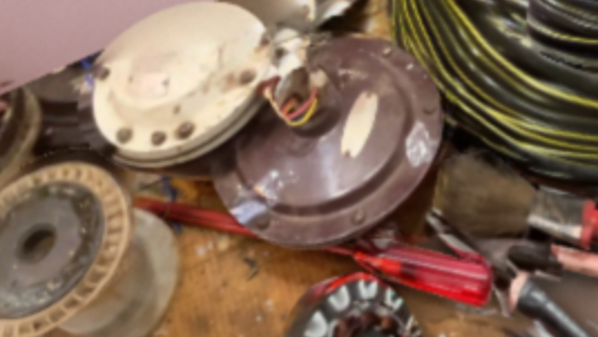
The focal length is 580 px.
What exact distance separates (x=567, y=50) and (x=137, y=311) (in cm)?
38.5

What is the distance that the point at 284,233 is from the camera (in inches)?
16.99

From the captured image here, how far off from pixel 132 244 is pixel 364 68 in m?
0.224

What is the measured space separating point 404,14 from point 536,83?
0.511 ft

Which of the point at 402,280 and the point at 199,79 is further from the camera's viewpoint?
the point at 199,79

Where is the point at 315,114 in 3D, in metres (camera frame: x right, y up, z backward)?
(0.013, 0.039, -0.415)

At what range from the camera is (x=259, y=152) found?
45.2 cm

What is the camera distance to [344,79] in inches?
17.85

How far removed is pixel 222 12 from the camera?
0.501 m

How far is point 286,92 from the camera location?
0.428 m

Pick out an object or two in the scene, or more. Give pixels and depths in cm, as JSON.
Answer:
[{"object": "black cable coil", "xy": [563, 126], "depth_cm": 39.7}, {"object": "red handled paint brush", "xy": [509, 208], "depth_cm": 40.9}, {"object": "tan flanged spool", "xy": [68, 260], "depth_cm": 42.6}, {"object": "brown motor housing", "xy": [349, 103], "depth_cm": 44.1}]

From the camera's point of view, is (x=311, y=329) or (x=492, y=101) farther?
(x=492, y=101)

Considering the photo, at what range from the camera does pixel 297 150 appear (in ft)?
1.443

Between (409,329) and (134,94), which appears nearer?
(409,329)

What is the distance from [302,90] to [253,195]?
0.289 feet

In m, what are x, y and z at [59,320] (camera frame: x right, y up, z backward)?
(-0.148, -0.092, -0.413)

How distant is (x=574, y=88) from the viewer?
0.392 m

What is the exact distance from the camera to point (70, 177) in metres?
0.460
